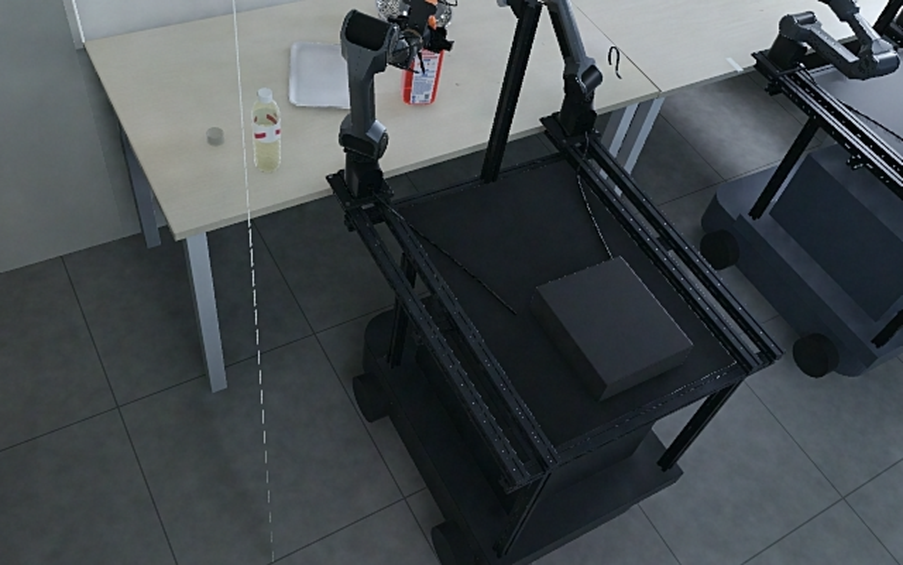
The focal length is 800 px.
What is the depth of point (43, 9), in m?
1.922
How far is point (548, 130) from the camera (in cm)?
206.2
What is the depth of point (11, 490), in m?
2.076
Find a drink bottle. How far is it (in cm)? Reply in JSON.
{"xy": [270, 163], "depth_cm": 182.9}
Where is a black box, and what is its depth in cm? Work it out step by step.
Pixel: (604, 352)
Edges: (574, 274), (648, 379)
Apparent span = sqrt((648 - 574)^2 + (379 - 274)^2) = 128 px
Real span ≈ 26.9 cm
Depth = focal length * real span / apparent span = 800 * 26.9 / 128 = 168.1 cm
